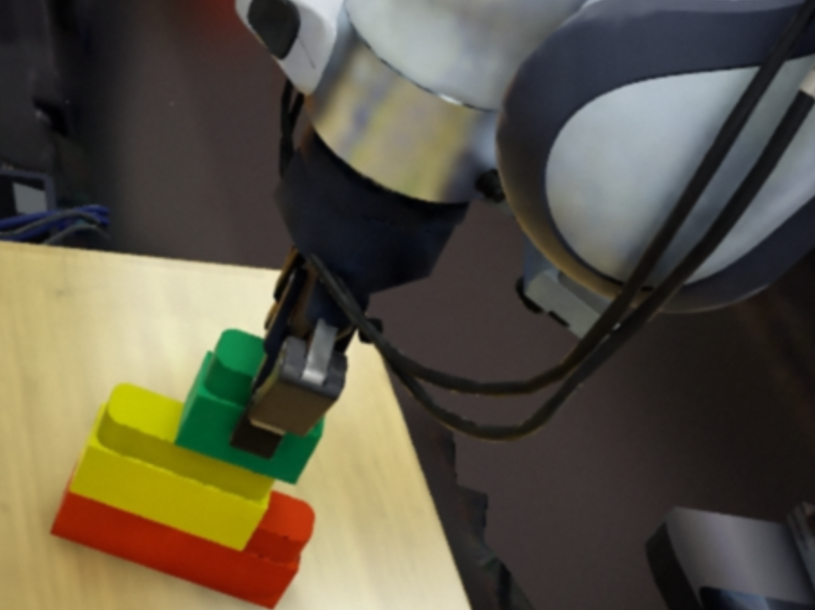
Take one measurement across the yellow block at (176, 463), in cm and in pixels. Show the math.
True span ≈ 9.5 cm
Edge pixels: (89, 433), (269, 496)
Span in pixels = √((269 − 89)² + (496 − 433)²) = 191 px
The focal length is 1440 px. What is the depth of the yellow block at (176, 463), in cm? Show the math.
Depth = focal length × true span / span in pixels = 1440 × 9.5 / 191 = 71.6 cm
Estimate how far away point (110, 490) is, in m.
0.72
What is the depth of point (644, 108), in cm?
40.4
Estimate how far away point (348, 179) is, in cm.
56.2
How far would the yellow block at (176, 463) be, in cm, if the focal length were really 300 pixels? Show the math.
Depth = focal length × true span / span in pixels = 300 × 9.5 / 191 = 14.9 cm
